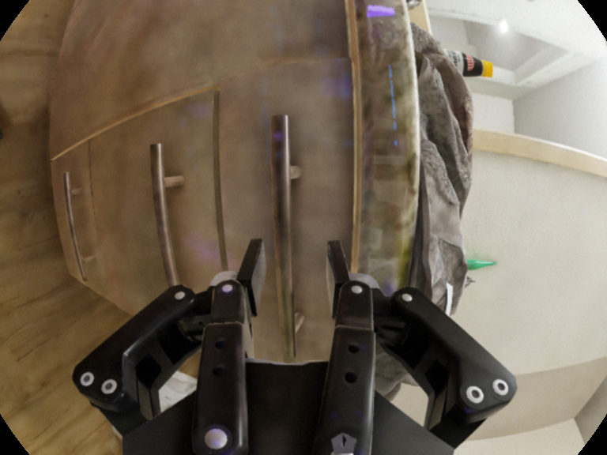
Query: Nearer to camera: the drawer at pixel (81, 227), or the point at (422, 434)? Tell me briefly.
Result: The point at (422, 434) sits closer.
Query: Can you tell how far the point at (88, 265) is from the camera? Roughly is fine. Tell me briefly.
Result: 36 cm, roughly.
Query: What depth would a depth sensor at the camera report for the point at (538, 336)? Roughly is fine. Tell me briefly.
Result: Roughly 57 cm from the viewpoint.
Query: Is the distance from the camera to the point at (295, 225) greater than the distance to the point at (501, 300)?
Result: No
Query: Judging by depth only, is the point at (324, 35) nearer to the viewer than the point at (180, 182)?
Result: Yes
